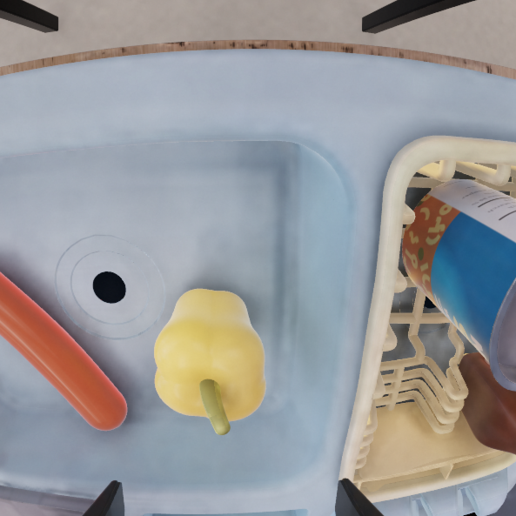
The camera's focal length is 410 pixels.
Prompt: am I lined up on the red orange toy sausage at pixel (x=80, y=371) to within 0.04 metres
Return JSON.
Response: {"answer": false}

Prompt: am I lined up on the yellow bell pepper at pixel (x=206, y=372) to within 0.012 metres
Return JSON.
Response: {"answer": false}

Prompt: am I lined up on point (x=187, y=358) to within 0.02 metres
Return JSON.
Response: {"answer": false}

